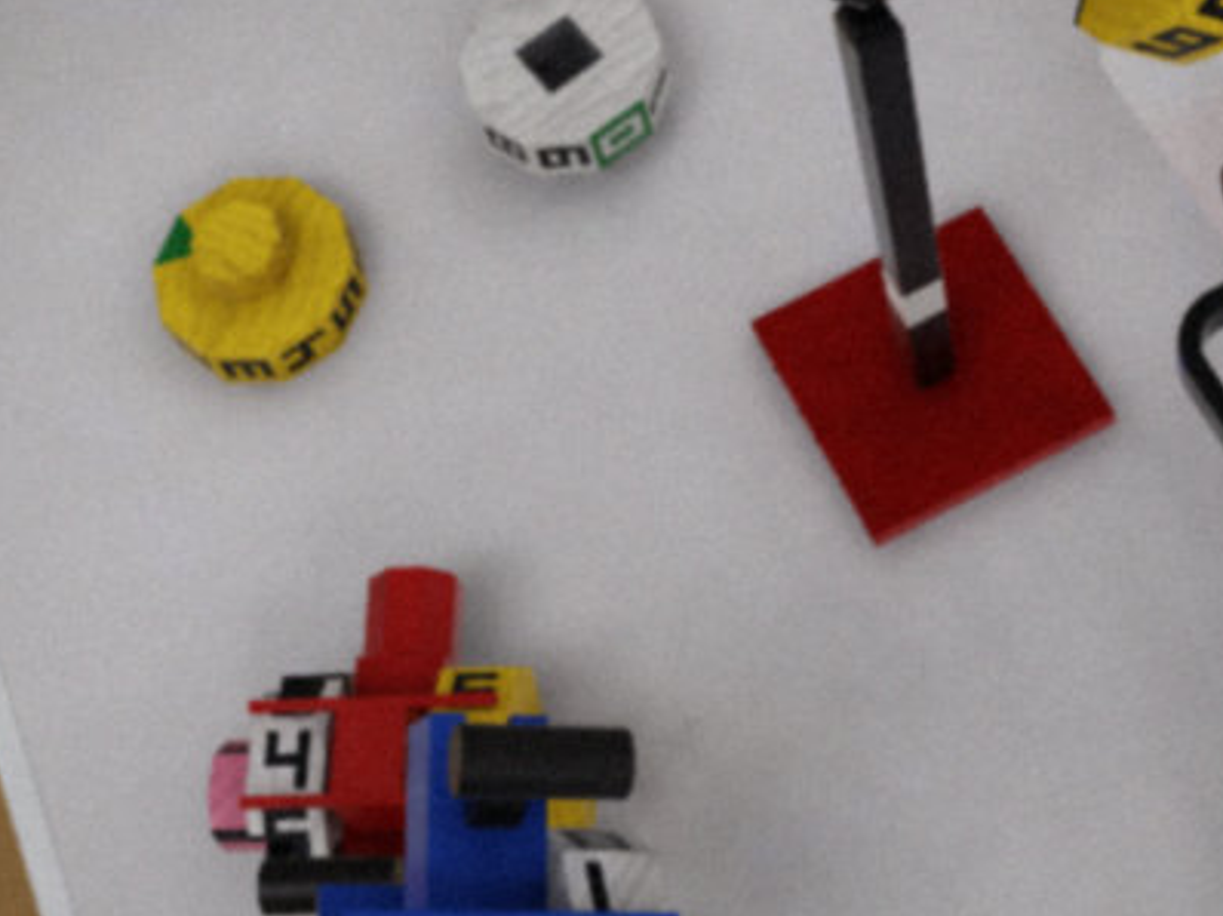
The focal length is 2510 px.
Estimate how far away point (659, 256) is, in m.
0.757
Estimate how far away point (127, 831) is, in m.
0.695
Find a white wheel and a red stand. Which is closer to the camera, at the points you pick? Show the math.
White wheel: pixel (573, 53), depth ≈ 77.7 cm
Red stand: pixel (966, 407), depth ≈ 70.5 cm
Compare the depths: 70.5 < 77.7
Closer to the camera: red stand
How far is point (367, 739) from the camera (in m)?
0.621
